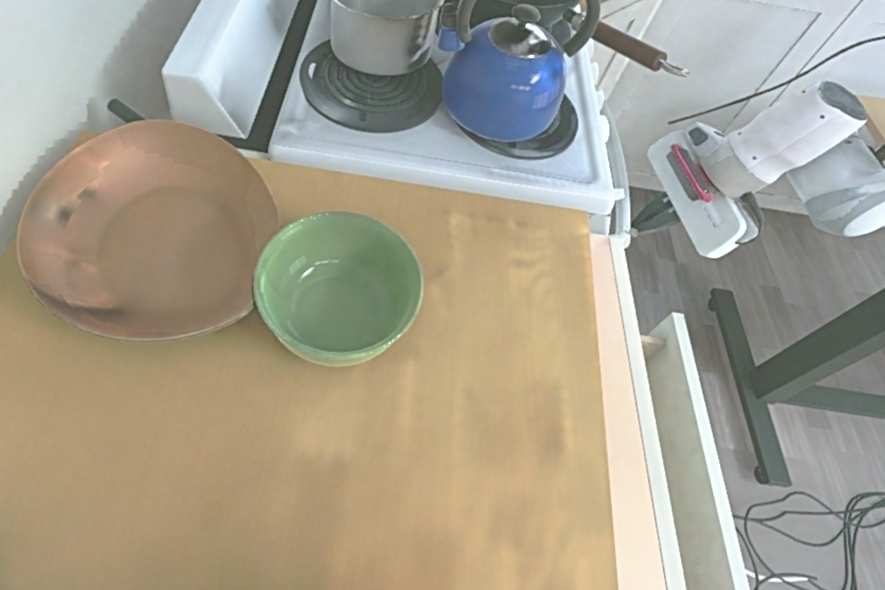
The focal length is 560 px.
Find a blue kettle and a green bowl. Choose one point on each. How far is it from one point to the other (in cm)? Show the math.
Blue kettle: at (493, 77), depth ≈ 67.9 cm
Green bowl: at (358, 286), depth ≈ 61.9 cm
Gap in the image plane ≈ 29.0 cm
Depth gap = 67.9 - 61.9 = 6.0 cm
Total distance = √(gap in the image plane² + depth gap²) = √(29.0² + 6.0²) = 29.6 cm
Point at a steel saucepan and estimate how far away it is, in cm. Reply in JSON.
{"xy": [370, 12], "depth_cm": 85.2}
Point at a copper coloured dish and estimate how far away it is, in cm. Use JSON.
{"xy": [133, 201], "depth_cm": 65.4}
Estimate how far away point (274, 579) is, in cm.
45.2
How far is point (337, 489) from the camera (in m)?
0.498
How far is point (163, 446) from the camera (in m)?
0.502
